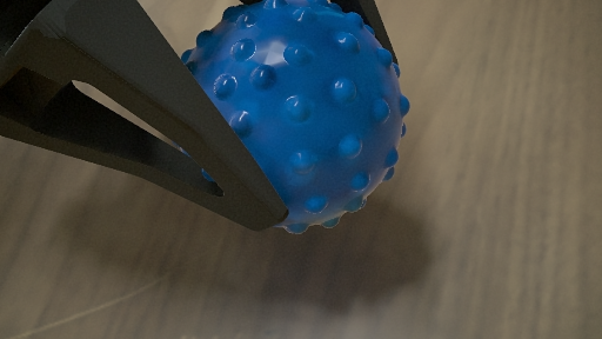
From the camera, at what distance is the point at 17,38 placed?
0.725 ft

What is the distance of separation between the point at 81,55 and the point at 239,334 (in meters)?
0.105

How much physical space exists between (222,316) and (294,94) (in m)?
0.078

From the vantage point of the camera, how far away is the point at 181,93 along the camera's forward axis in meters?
0.226

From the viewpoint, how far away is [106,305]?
297 mm

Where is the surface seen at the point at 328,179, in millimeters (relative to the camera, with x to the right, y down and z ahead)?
(7, 2, 249)

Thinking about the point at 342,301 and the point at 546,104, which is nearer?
the point at 342,301

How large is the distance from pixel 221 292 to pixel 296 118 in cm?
7.5

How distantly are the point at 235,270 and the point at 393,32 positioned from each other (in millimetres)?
111

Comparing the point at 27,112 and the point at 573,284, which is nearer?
the point at 27,112

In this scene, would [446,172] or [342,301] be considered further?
[446,172]

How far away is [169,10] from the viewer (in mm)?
383

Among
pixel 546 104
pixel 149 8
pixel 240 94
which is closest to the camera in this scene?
pixel 240 94

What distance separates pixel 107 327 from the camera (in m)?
0.291

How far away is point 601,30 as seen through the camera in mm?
350

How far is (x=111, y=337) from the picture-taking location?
289mm

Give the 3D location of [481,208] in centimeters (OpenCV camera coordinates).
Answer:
(5.3, 1.2, 30.5)

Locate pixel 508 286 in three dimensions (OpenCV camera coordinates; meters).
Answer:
(0.057, 0.032, 0.286)

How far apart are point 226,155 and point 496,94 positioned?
129 millimetres

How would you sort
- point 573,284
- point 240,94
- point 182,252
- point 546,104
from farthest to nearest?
point 546,104 > point 182,252 > point 573,284 > point 240,94

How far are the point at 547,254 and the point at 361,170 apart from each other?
7.1cm

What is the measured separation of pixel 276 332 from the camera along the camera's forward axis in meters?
0.284

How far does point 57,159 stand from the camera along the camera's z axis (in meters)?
0.338
